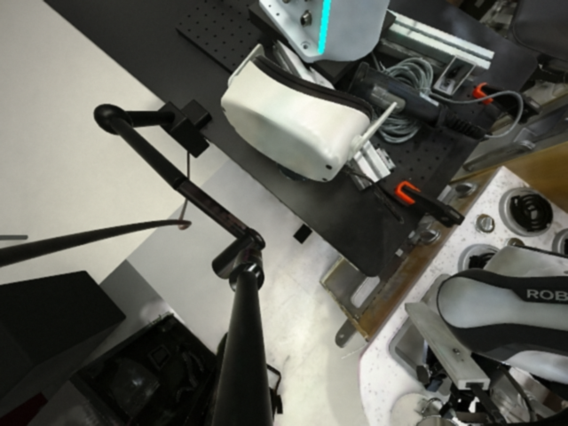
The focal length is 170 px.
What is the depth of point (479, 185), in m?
0.508
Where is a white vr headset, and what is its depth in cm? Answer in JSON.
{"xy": [325, 130], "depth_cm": 17.1}
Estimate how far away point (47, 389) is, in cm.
89.8
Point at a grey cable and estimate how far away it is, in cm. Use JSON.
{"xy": [407, 70], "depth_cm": 32.2}
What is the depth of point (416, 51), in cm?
33.6
